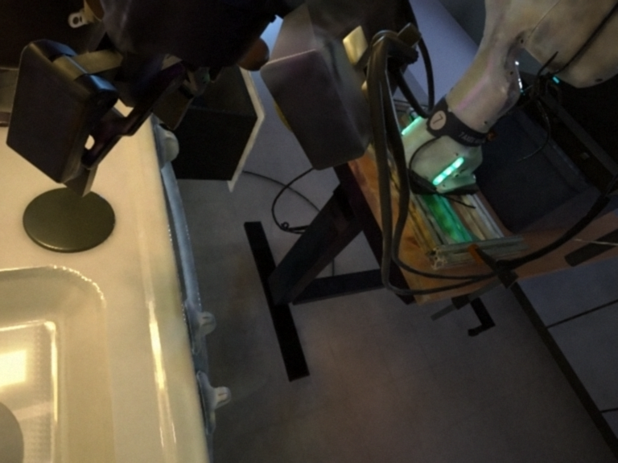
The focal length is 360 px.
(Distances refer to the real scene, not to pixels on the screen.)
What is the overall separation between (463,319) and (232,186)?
140.2 cm

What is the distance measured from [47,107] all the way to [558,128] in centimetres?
95.5

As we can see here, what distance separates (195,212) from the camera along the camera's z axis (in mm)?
1464

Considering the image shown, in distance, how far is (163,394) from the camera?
0.872 ft

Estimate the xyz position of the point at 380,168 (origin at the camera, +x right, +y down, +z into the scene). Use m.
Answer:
(0.026, -0.023, 0.130)

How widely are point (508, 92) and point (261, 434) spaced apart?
3.700 ft

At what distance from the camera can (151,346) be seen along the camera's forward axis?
28.0cm

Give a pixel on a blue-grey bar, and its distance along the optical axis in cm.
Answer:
(189, 282), 49.0 cm

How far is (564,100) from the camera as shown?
0.847 meters

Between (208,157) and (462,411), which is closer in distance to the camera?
(208,157)

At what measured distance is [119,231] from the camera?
0.320 m

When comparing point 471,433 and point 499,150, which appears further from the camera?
point 471,433

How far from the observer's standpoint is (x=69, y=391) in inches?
10.43

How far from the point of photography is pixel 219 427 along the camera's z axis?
3.546 feet

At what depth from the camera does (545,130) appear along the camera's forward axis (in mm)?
827

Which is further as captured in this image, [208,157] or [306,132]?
[208,157]

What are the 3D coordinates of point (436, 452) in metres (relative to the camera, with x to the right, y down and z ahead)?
(0.481, 0.837, 1.348)

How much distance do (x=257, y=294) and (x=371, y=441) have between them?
0.662m

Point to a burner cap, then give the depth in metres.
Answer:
(66, 227), 0.299 metres
